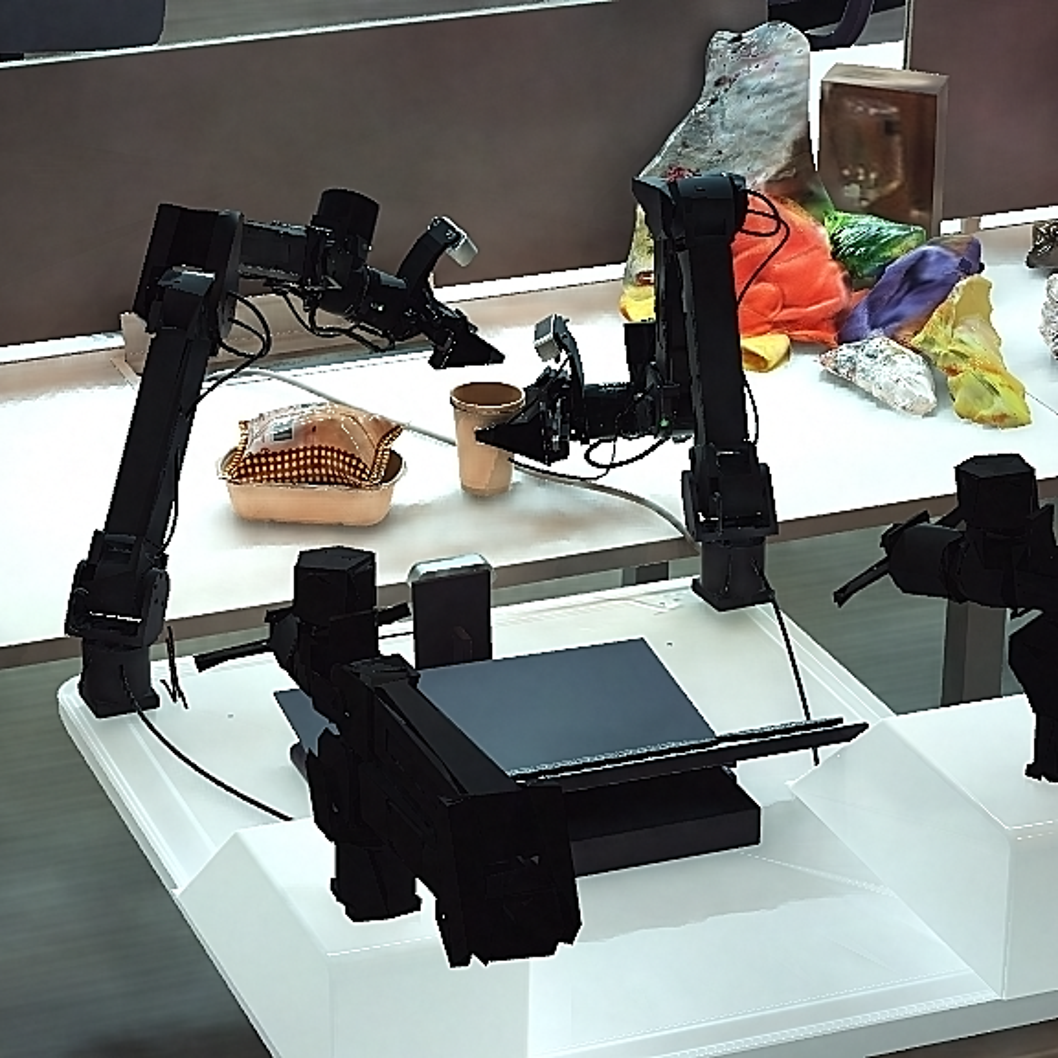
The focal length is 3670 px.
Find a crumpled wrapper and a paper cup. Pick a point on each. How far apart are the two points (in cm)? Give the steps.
Crumpled wrapper: at (902, 382), depth ~ 394.0 cm
Paper cup: at (471, 392), depth ~ 374.8 cm
Difference across the image ~ 47.0 cm
Depth difference = 394.0 - 374.8 = 19.2 cm
Total distance = sqrt(difference across the image**2 + depth difference**2) = sqrt(47.0**2 + 19.2**2) = 50.8 cm
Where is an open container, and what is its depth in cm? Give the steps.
Pixel: (267, 502)
Opposite edges: (236, 513), (394, 485)
Apparent span = sqrt((394 - 236)**2 + (513 - 485)**2) = 160 px
Physical span ~ 16.4 cm
Distance from the camera = focal length * physical span / apparent span = 3670 * 16.4 / 160 = 376.2 cm
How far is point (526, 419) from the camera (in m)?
3.67
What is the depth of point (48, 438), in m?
3.89
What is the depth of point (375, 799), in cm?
259.5
